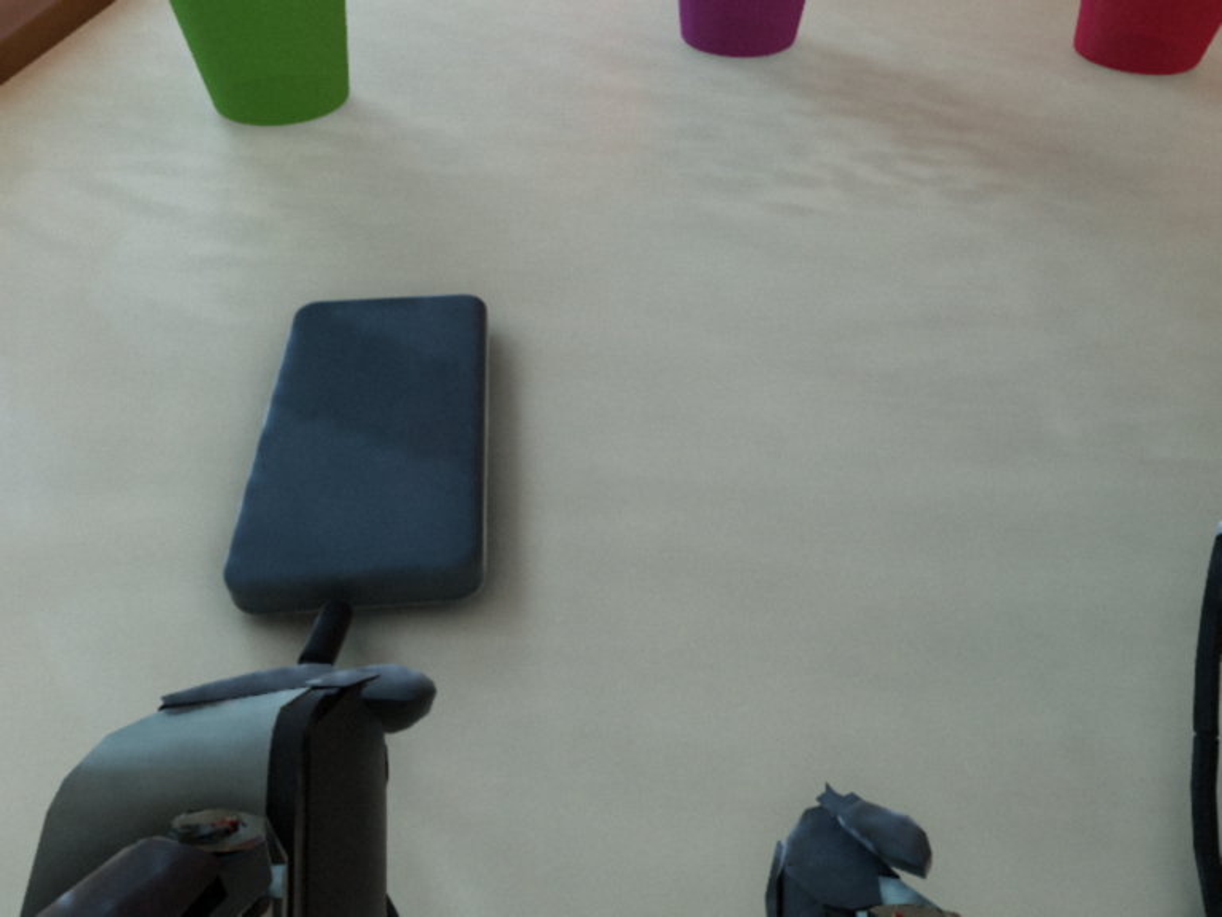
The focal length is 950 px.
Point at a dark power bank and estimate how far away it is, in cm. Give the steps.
Position in the image: (381, 417)
Edges: (254, 455), (486, 455)
Apparent span = 486 − 254 = 232 px
Actual span ≈ 5.5 cm
Depth = focal length × actual span / apparent span = 950 × 5.5 / 232 = 22.5 cm
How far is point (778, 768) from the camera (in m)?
0.180
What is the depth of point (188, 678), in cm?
19.4
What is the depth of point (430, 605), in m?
0.208
